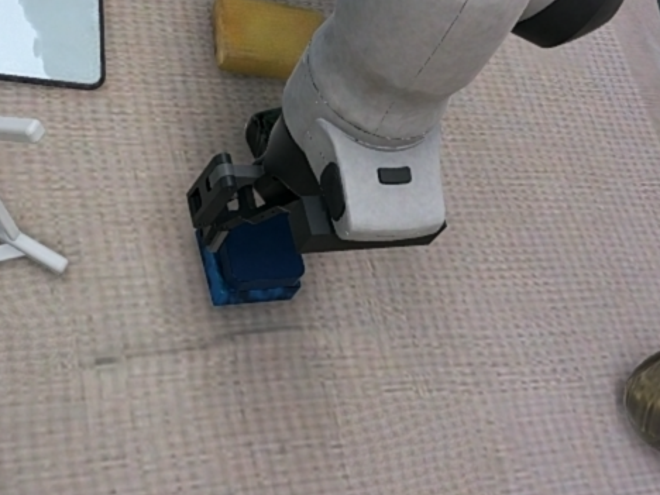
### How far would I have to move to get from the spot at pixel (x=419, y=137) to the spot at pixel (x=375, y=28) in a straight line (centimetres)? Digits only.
9.0

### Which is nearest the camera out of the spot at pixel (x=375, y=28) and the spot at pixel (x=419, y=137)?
spot at pixel (x=375, y=28)

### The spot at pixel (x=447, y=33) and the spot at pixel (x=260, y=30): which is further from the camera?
spot at pixel (x=260, y=30)

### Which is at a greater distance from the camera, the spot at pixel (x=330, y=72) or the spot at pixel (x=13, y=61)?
spot at pixel (x=13, y=61)

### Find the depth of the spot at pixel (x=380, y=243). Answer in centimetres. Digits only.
58.4

